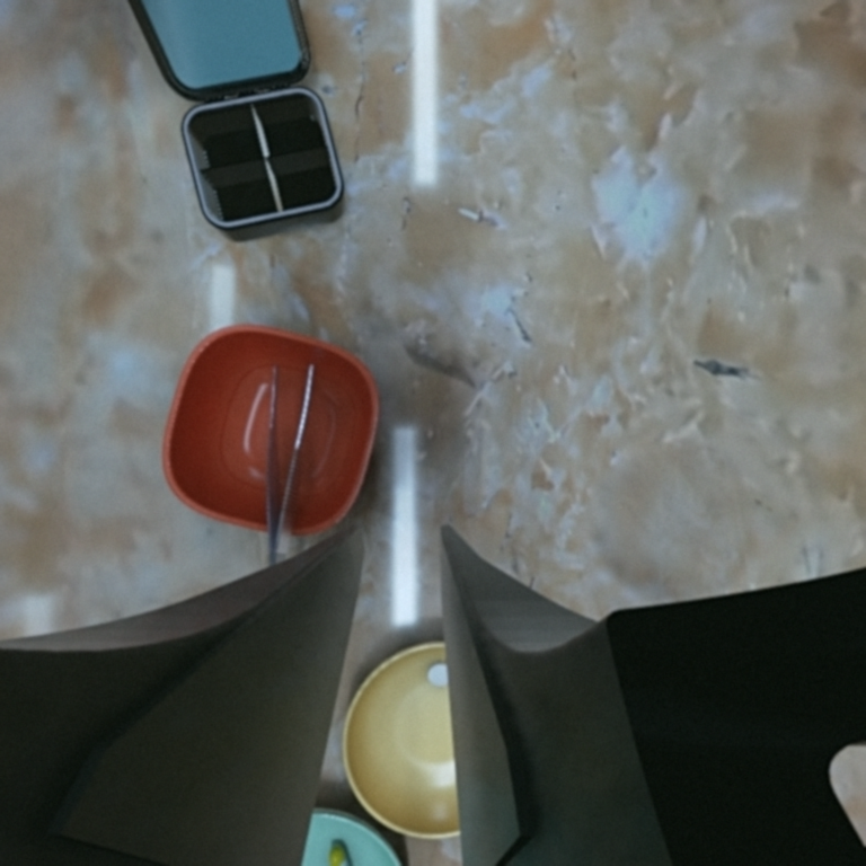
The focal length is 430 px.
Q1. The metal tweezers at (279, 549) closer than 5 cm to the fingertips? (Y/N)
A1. N

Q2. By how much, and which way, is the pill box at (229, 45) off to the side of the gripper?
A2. 9.0 cm left

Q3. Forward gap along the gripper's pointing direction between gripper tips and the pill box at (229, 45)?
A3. roughly 20.6 cm

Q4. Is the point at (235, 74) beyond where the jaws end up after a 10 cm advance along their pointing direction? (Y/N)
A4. Y

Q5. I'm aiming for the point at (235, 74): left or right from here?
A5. left

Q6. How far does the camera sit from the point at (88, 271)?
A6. roughly 22.7 cm

